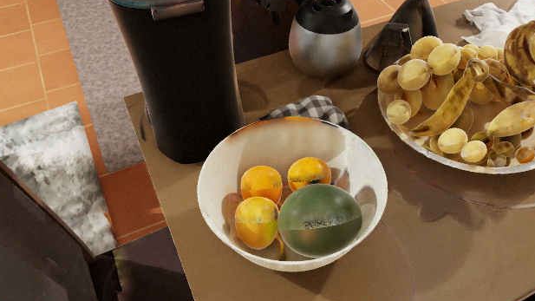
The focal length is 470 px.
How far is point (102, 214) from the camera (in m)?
1.550
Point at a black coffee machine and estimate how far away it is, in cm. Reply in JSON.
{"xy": [176, 51], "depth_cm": 61.1}
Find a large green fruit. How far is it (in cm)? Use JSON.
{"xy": [337, 217], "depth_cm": 57.6}
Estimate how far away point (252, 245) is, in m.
0.629
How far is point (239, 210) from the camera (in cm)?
62.7
